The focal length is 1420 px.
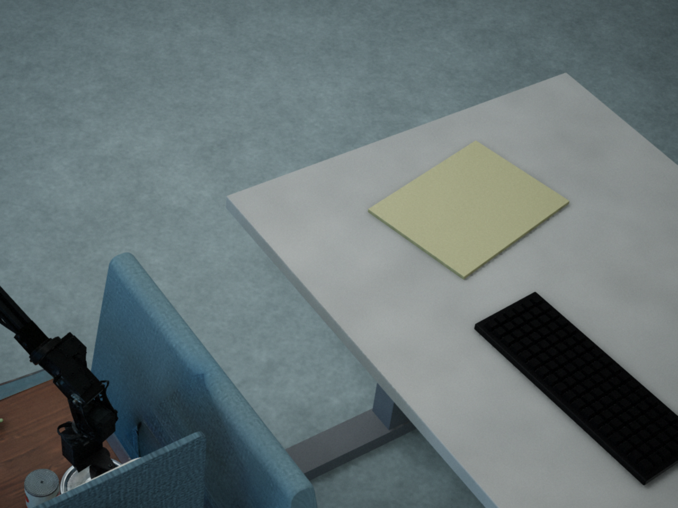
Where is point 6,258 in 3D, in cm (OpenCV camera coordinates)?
(-75.3, 1.0, 320.8)

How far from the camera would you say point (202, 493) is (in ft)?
5.598

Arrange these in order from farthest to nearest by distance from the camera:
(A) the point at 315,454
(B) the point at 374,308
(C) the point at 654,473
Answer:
1. (A) the point at 315,454
2. (B) the point at 374,308
3. (C) the point at 654,473

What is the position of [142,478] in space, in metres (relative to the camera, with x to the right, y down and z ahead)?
(-0.223, 0.255, 1.610)

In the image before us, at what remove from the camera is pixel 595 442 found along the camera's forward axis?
6.694ft

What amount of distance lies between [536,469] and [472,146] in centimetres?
70.0

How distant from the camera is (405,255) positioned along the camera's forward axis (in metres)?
2.286

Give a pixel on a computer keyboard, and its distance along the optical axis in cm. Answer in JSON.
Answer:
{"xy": [557, 348], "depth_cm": 214.3}

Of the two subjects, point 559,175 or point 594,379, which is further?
point 559,175

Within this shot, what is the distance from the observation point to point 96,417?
181.2cm

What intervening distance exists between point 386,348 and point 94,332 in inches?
43.81

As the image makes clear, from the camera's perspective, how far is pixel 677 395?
2.122 meters

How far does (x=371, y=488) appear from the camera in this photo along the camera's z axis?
2.838 metres

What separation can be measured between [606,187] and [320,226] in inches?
20.39

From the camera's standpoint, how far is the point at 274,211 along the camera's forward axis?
2.332 meters

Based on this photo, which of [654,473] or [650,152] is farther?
[650,152]

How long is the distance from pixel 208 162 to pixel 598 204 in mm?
1341

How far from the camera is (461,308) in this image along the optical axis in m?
2.211
